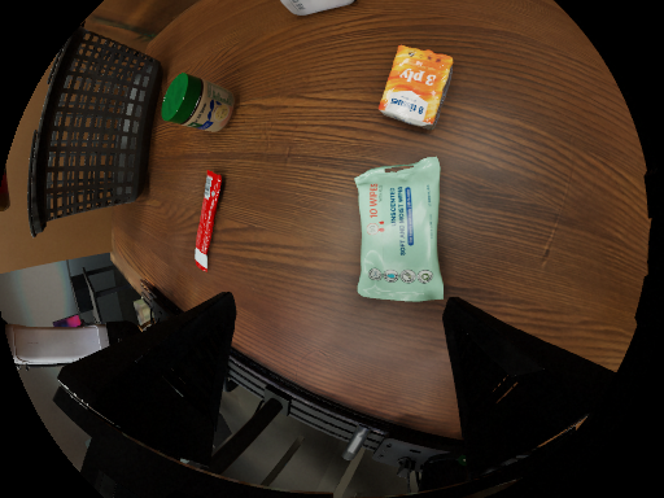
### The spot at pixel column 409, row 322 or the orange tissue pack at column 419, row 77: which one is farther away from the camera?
The spot at pixel column 409, row 322.

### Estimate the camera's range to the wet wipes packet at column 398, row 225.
Around 7.3 in.

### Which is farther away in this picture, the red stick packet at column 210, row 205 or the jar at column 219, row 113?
The red stick packet.

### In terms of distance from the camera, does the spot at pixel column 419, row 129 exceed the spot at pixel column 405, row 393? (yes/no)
No.

